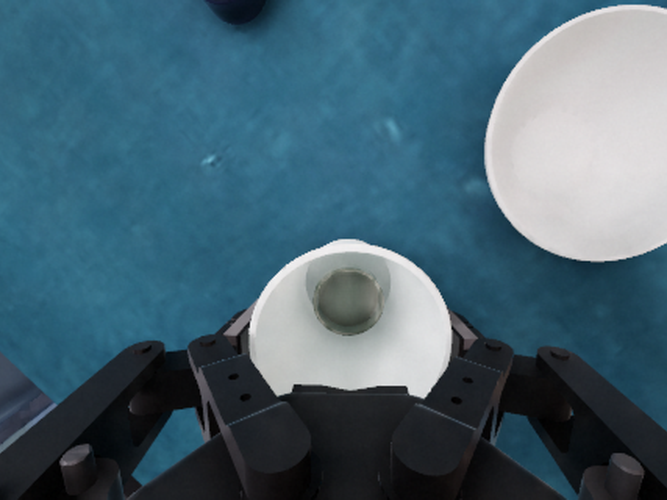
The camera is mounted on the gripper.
1. Along the viewing direction, how far away is the spot at pixel (659, 136)?
16.7 cm
2. I'm wondering how far the spot at pixel (72, 407) is from the spot at pixel (633, 299).
29.3 cm
3. How far off is the spot at pixel (238, 11) from the spot at pixel (71, 177)?
16.0 cm
4. More than 55 cm between the camera and the spot at pixel (71, 177)? Return a boolean.
false
5. I wonder if the spot at pixel (480, 83) is further away from the camera than the spot at pixel (72, 407). Return a boolean.
true
6. Please report the distance between the lens and the spot at pixel (633, 299).
20.7 cm
